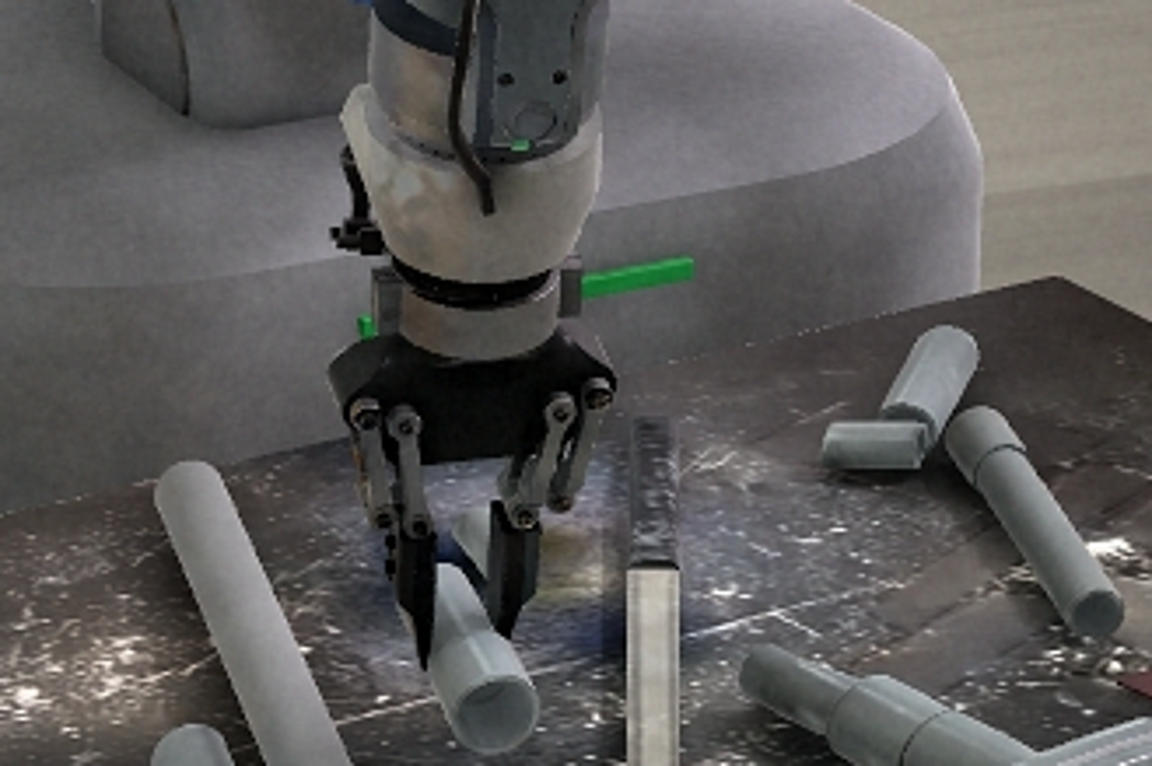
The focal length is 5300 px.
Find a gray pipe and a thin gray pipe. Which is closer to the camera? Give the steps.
Gray pipe: pixel (460, 662), depth ≈ 176.6 cm
Thin gray pipe: pixel (992, 456), depth ≈ 201.8 cm
Depths: 176.6 < 201.8
Closer to the camera: gray pipe
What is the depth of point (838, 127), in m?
2.360
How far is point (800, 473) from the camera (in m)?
2.056
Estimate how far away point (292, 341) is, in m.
2.250
